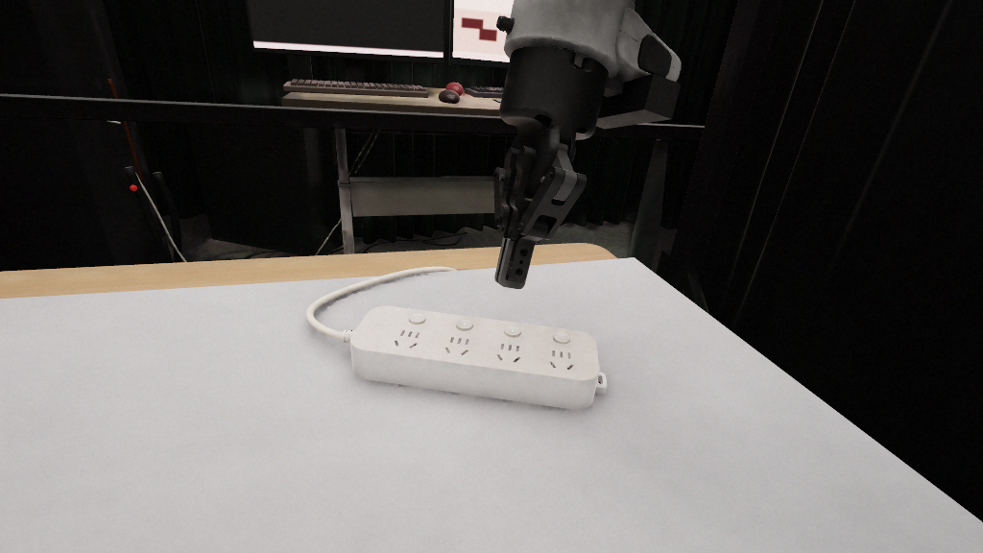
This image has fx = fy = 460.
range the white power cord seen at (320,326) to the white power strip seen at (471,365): 15.1 cm
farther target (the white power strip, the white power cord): the white power cord
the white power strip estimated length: 22.1 cm
